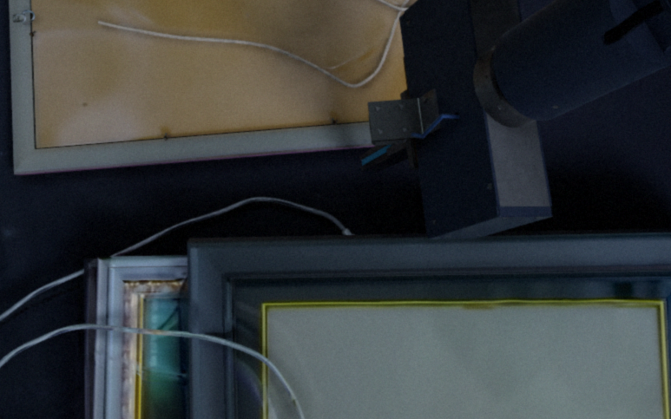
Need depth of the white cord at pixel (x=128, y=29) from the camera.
About 0.620 meters.
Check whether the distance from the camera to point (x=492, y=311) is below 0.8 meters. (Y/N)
Y
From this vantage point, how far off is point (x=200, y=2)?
Estimated at 0.624 meters.
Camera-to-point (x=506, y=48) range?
Looks like 0.385 meters.
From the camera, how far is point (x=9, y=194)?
Looks like 0.628 meters.
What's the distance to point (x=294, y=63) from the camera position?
It's about 0.613 meters away.
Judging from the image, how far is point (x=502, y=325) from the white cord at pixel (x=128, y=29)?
approx 0.404 meters
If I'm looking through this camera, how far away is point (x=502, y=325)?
Maybe 0.528 meters.
